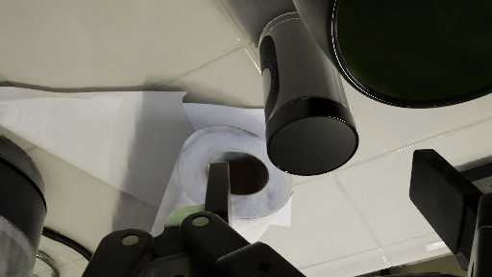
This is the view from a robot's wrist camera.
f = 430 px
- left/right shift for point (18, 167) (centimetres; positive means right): -19.4
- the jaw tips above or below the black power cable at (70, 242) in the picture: above
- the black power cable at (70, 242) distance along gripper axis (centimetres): 21.7
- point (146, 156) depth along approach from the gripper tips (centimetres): 16.2
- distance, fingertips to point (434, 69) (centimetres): 6.8
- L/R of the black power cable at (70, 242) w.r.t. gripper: left
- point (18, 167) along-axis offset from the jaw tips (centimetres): 14.5
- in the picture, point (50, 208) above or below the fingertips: below
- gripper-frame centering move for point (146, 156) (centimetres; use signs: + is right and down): [-10.2, 6.4]
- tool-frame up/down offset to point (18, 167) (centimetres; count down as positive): 6.4
